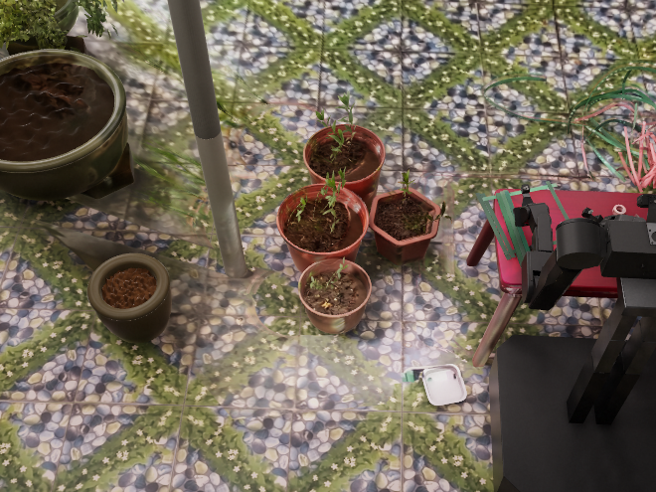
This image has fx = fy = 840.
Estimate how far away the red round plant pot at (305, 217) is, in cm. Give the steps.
Actual span ≈ 36.4 cm
Edge pixels: (286, 244), (365, 204)
Apparent span = √((365 − 286)² + (244 − 204)²) = 89 px
Depth = focal length × actual span ÷ apparent span = 840 × 36.4 ÷ 89 = 343.6 cm
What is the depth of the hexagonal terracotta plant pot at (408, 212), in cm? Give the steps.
Actual span ≈ 29.7 cm
Edge pixels: (377, 250), (426, 197)
Apparent span = √((426 − 377)² + (250 − 197)²) = 72 px
Depth = focal length × actual span ÷ apparent span = 840 × 29.7 ÷ 72 = 346.5 cm
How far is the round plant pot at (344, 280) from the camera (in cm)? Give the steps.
Actual span ≈ 27.9 cm
Edge pixels: (323, 263), (352, 328)
Apparent span = √((352 − 323)² + (328 − 263)²) = 71 px
Depth = focal length × actual span ÷ apparent span = 840 × 27.9 ÷ 71 = 330.1 cm
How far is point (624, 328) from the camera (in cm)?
235.9
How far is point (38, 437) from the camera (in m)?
3.007
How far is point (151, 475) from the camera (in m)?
2.942
